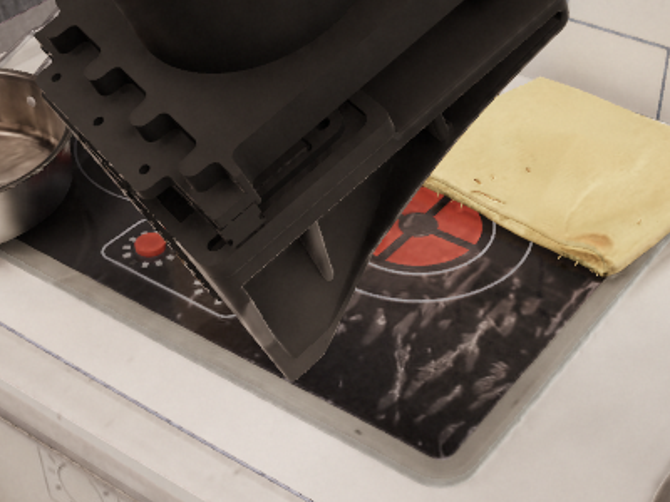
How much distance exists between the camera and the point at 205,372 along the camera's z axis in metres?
0.413

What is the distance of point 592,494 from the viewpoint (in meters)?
0.365

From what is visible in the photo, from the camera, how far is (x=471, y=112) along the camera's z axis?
0.887 feet

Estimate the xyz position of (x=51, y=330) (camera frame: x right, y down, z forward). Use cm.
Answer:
(-10.1, 2.8, 43.2)

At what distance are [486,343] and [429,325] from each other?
2.2 cm

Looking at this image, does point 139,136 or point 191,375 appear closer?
point 139,136

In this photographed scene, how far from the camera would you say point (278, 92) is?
23.7 cm

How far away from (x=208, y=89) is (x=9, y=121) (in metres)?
0.300

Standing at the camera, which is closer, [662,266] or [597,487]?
[597,487]

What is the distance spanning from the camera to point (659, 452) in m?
0.377

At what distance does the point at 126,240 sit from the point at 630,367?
7.70 inches

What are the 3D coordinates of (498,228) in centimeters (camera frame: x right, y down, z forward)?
(6.3, -0.9, 46.4)

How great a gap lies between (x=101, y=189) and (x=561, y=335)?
198mm

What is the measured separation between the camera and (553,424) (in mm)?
388

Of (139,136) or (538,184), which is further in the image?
(538,184)

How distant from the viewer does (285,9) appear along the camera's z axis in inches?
9.18

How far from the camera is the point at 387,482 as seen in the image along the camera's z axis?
0.372 meters
